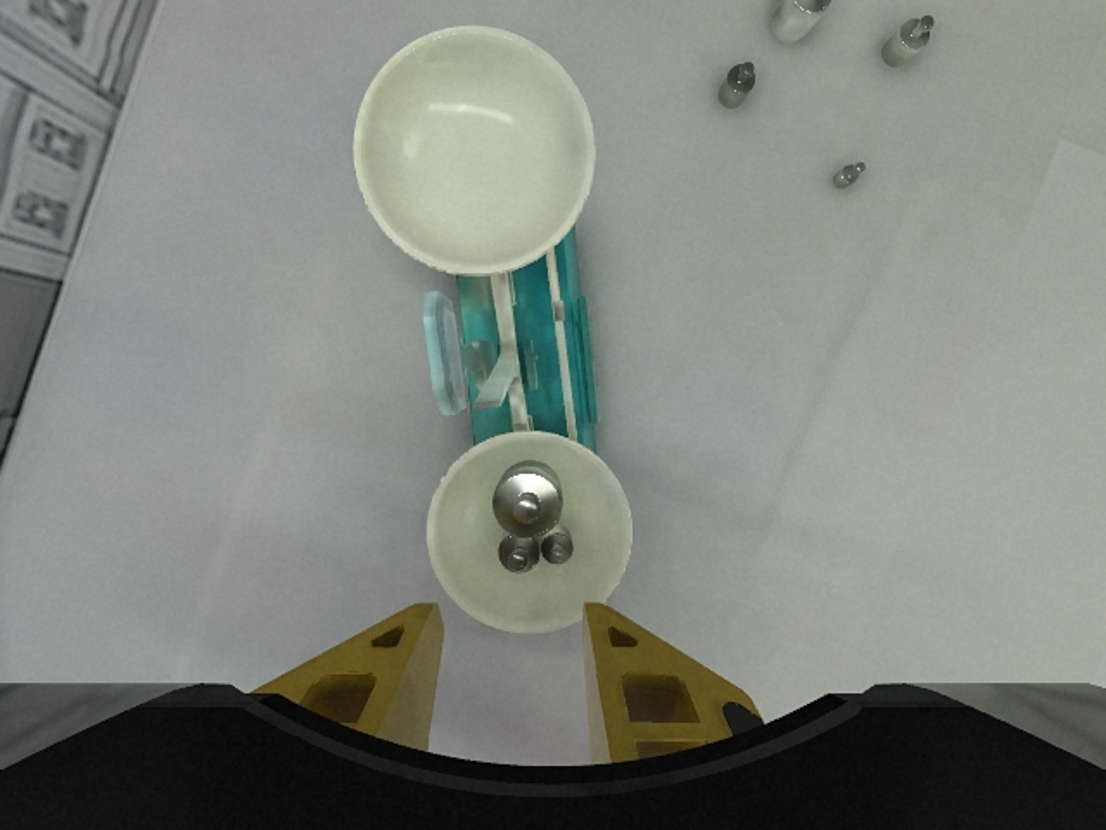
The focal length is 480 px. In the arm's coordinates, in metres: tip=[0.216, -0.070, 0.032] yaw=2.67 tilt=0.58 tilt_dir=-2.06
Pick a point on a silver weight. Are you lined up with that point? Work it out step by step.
Silver weight: pixel (527, 510)
Spot straight below the gripper: (523, 541)
Error right in the image ≈ 0.002 m
Error up in the image ≈ 0.014 m
Image right, in the arm's axes = (cos(yaw), sin(yaw)) = (cos(2.67), sin(2.67)) = (-0.891, 0.454)
Image up, in the arm's axes = (-sin(yaw), cos(yaw)) = (-0.454, -0.891)
Move = error right × image right + error up × image up = 0.002 × (-0.891, 0.454) + 0.014 × (-0.454, -0.891) = (-0.008, -0.012) m
Target = tip + move = (0.216, -0.070) + (-0.008, -0.012) = (0.208, -0.082) m
Distance to move = √((-0.008)² + (-0.012)²) = 0.014 m
Lined up (within 0.02 m)? 0.014 < 0.02, so yes
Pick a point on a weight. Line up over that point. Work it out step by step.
Weight: pixel (555, 545)
Spot straight below the gripper: (523, 541)
Error right in the image ≈ 0.011 m
Error up in the image ≈ -0.003 m
Image right, in the arm's axes = (cos(yaw), sin(yaw)) = (cos(2.67), sin(2.67)) = (-0.891, 0.454)
Image up, in the arm's axes = (-sin(yaw), cos(yaw)) = (-0.454, -0.891)
Move = error right × image right + error up × image up = 0.011 × (-0.891, 0.454) + (-0.003) × (-0.454, -0.891) = (-0.008, 0.008) m
Target = tip + move = (0.216, -0.070) + (-0.008, 0.008) = (0.208, -0.062) m
Distance to move = √((-0.008)² + 0.008²) = 0.011 m
Already lined up (within 0.02 m)? 0.011 < 0.02, so yes
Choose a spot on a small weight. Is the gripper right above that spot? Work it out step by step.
Small weight: pixel (743, 76)
Spot straight below the gripper: (523, 541)
Error right in the image ≈ 0.098 m
Error up in the image ≈ 0.193 m
Image right, in the arm's axes = (cos(yaw), sin(yaw)) = (cos(2.67), sin(2.67)) = (-0.891, 0.454)
Image up, in the arm's axes = (-sin(yaw), cos(yaw)) = (-0.454, -0.891)
Move = error right × image right + error up × image up = 0.098 × (-0.891, 0.454) + 0.193 × (-0.454, -0.891) = (-0.175, -0.127) m
Target = tip + move = (0.216, -0.070) + (-0.175, -0.127) = (0.041, -0.197) m
Distance to move = √((-0.175)² + (-0.127)²) = 0.216 m
Lined up (within 0.02 m)? 0.216 ≥ 0.02, so no
